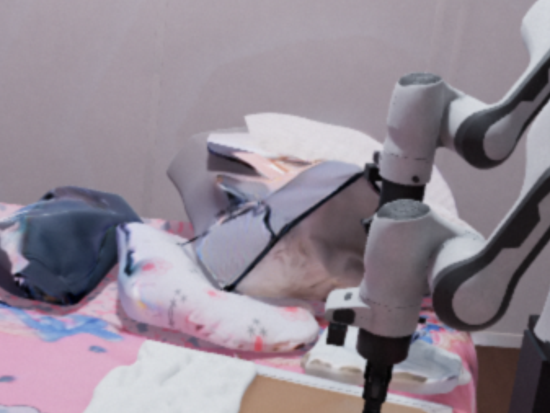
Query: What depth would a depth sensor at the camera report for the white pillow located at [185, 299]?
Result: Around 2.16 metres
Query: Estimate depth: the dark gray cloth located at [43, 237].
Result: Around 2.27 metres
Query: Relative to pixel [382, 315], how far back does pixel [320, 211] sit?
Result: Around 0.60 metres
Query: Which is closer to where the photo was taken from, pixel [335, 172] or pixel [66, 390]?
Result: Pixel [66, 390]
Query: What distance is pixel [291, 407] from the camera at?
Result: Around 1.96 metres
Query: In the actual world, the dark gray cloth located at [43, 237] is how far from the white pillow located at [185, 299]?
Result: Around 0.31 metres
